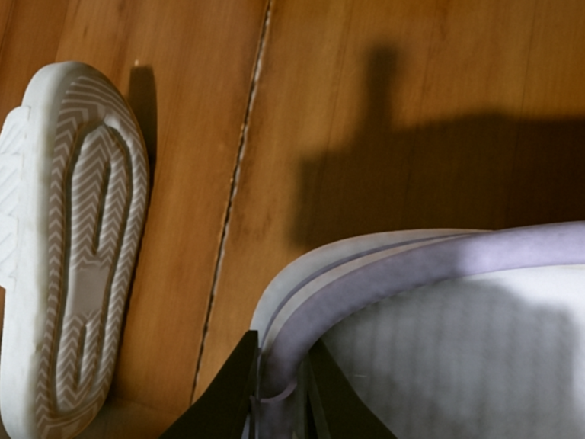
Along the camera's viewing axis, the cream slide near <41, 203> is 215 millimetres out.
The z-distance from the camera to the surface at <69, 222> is 239 millimetres.
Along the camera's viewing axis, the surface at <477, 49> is 289 millimetres out.
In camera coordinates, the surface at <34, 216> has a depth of 215 millimetres.
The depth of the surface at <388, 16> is 303 millimetres.
